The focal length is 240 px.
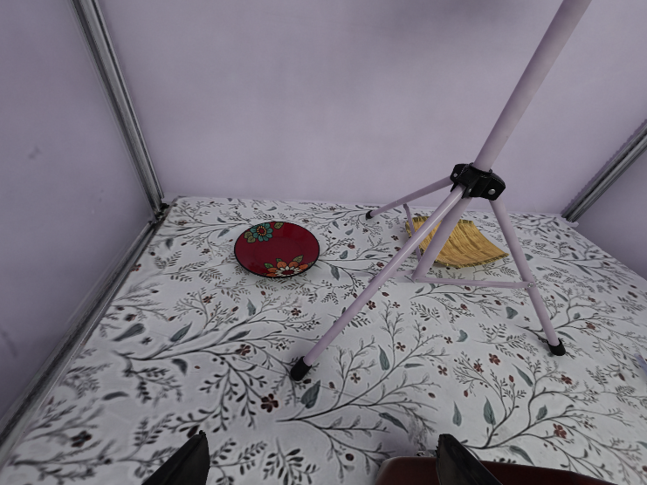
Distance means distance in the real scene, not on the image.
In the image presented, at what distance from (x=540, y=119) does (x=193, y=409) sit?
882mm

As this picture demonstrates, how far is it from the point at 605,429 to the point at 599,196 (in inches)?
28.07

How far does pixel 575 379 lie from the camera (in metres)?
0.350

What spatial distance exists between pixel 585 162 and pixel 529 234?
0.270 meters

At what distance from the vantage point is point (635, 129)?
619 mm

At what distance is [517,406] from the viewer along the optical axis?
0.311m

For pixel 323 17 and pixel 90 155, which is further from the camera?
pixel 323 17

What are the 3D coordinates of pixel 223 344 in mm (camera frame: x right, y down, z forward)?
(-134, 138, 329)

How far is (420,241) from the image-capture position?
0.925 feet

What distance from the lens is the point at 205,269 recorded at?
1.389ft

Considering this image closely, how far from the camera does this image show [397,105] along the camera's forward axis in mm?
526

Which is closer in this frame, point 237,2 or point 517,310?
point 237,2

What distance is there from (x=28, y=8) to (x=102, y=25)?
10.7 cm

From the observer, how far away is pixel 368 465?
0.251 m

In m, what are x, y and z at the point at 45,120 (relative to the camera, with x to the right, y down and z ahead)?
(-0.352, -0.154, 0.318)

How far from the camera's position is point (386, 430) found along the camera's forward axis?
0.276m

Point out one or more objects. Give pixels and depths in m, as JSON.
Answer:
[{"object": "dark red round plate", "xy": [283, 251], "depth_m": 0.470}, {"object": "music stand", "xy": [561, 26], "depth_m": 0.195}]

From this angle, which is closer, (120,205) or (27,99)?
(27,99)
